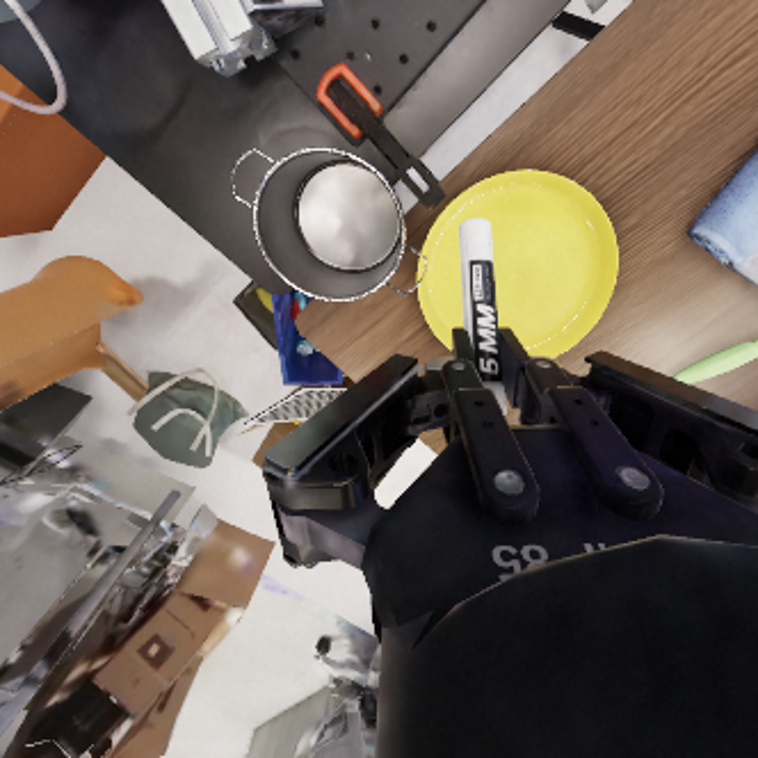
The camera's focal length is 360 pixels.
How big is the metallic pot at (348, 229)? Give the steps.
True size ≈ 9.6 cm
Edges: (262, 255), (394, 189)
Apparent size = √((394 − 262)² + (255 − 189)²) = 148 px
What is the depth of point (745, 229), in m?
0.309
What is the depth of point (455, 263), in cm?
33.5
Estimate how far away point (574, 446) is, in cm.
8.8
